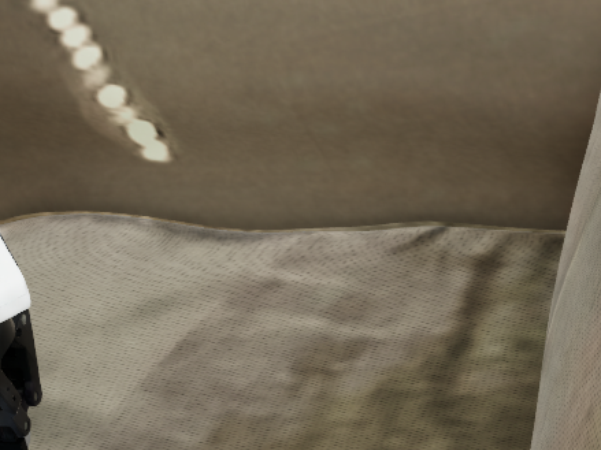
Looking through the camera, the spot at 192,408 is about one hundred twelve centimetres away.
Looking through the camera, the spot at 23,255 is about one hundred thirty-one centimetres away.
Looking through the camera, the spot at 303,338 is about one hundred seventeen centimetres away.
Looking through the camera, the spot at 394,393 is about one hundred eleven centimetres away.
